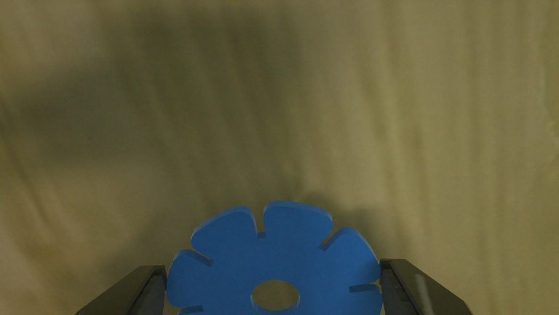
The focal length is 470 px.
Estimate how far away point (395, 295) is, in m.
0.08
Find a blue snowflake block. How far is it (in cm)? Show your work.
Pixel: (215, 282)
Edges: (174, 257), (376, 257)
Span in the image = 376 - 174 = 202 px
Actual span ≈ 3.7 cm
Depth = focal length · actual span / span in the image = 470 · 3.7 / 202 = 8.6 cm
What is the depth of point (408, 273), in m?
0.08
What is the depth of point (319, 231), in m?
0.08
